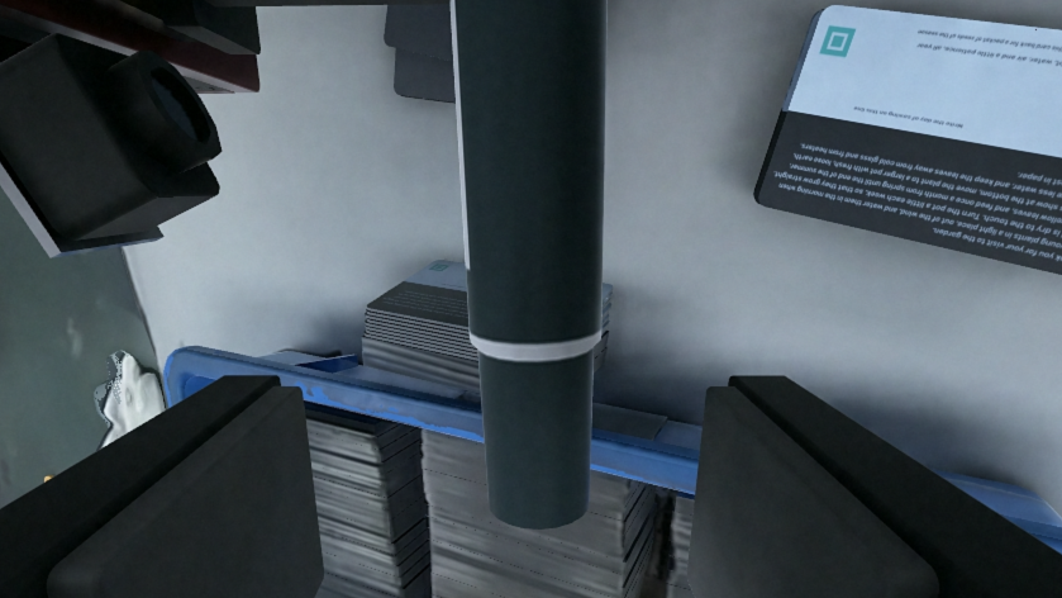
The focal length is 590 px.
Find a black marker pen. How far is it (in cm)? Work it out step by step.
Pixel: (553, 316)
Edges: (462, 213), (603, 213)
Apparent size = 603 - 462 = 141 px
Actual size ~ 2.2 cm
Distance = focal length * actual size / apparent size = 590 * 2.2 / 141 = 9.2 cm
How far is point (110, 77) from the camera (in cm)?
8.6
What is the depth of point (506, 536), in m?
0.23
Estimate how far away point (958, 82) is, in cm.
15.5
